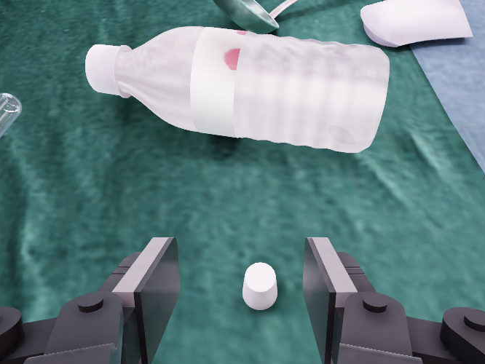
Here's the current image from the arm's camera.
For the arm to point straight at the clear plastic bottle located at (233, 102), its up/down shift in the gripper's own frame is 5 cm up.
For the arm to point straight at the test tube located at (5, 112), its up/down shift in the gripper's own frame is 4 cm up.
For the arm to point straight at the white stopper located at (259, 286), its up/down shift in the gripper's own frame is 4 cm down.
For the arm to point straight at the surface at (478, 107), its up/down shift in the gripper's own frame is 4 cm up.
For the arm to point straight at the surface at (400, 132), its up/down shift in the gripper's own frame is 3 cm up.
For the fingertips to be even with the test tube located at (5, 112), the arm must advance 16 cm.
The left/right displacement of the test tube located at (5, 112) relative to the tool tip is 18 cm left.
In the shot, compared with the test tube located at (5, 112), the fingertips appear lower.
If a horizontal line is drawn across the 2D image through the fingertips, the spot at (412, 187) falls above it.
